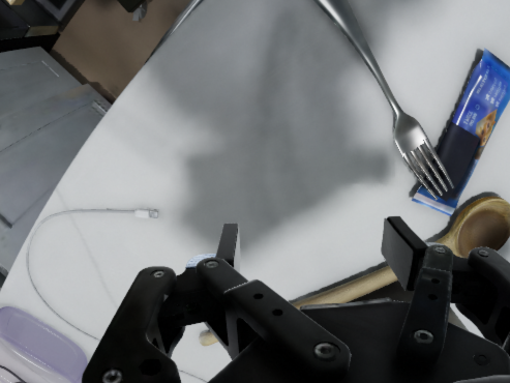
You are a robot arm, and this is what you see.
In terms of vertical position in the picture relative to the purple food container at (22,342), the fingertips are further up.
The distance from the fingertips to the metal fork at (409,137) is 123 mm.
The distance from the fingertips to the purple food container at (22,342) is 353 mm.
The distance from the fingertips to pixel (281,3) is 145 mm.
